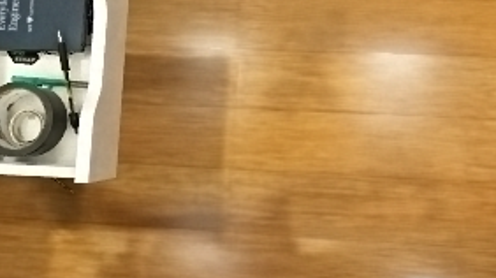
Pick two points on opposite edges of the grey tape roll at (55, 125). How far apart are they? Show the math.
Physical size ≈ 9.5 cm
Edge pixels: (24, 83), (24, 156)
Size in the image = 156 − 83 = 73 px
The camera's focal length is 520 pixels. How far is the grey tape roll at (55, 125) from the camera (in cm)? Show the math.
Distance = focal length × physical size ÷ size in the image = 520 × 9.5 ÷ 73 = 67.7 cm
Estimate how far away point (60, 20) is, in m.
0.710
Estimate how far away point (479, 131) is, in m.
1.144
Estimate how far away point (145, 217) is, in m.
1.185
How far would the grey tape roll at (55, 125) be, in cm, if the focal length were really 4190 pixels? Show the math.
Distance = focal length × physical size ÷ size in the image = 4190 × 9.5 ÷ 73 = 545.3 cm
